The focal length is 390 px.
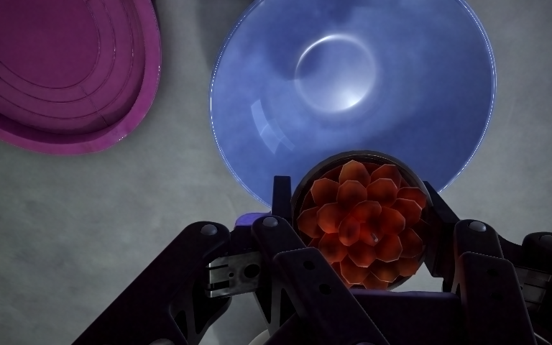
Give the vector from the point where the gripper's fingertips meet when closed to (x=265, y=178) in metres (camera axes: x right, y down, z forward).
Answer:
(-0.039, -0.006, 0.084)

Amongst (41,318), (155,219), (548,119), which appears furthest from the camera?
(41,318)

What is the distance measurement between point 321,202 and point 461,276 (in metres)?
0.050

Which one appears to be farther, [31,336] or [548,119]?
[31,336]

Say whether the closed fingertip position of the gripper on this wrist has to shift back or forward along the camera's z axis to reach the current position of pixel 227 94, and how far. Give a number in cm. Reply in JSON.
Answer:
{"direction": "forward", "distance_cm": 6.1}

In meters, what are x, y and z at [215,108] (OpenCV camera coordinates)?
(-0.033, -0.035, 0.213)

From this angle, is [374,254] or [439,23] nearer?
[374,254]

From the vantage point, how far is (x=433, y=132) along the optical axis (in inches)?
9.72

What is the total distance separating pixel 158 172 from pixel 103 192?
56 millimetres

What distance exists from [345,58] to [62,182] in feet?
0.829

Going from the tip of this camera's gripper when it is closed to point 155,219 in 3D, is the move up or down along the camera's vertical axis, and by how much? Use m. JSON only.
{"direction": "down", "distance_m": 0.032}

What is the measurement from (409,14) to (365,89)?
57 millimetres

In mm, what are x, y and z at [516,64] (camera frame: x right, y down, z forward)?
(161, -72, 260)

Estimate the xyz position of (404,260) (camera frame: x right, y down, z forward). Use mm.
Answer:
(44, 30, 133)

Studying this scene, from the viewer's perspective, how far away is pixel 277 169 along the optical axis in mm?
264

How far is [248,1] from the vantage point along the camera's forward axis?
0.249 metres

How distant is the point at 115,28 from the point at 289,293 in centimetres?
23.8

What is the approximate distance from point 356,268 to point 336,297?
0.047 metres

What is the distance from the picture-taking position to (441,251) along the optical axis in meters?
0.132

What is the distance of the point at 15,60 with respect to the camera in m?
0.275

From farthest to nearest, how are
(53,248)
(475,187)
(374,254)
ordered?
(53,248) → (475,187) → (374,254)

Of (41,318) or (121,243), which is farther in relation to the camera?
(41,318)

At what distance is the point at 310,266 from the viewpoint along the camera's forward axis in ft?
0.301

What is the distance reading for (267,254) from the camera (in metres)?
0.106

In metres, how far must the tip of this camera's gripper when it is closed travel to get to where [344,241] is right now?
0.048

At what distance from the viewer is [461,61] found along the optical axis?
0.707 ft

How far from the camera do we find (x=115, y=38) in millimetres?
263
